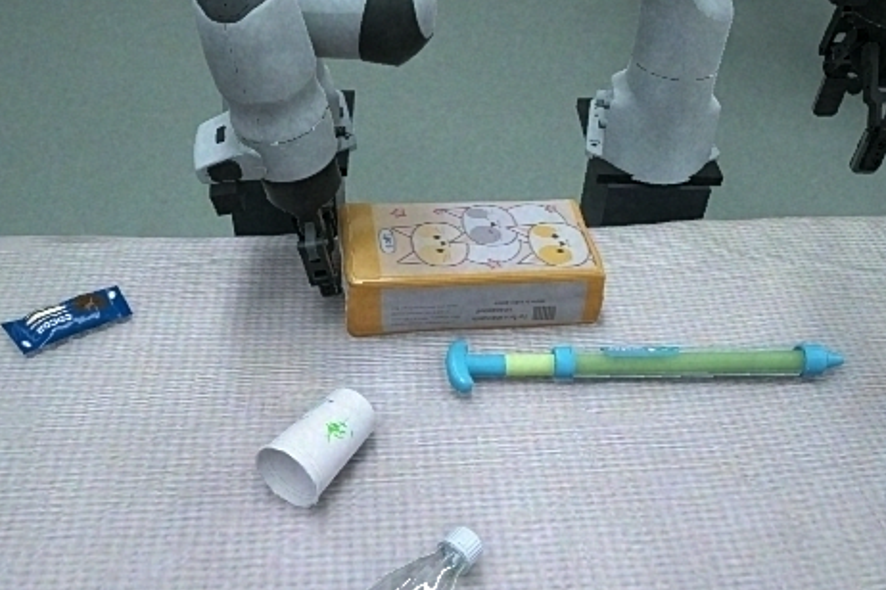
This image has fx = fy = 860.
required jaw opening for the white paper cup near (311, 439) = 5.6 cm
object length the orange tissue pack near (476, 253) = 27.2 cm
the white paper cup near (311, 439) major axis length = 11.5 cm
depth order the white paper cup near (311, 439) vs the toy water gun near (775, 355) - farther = The toy water gun
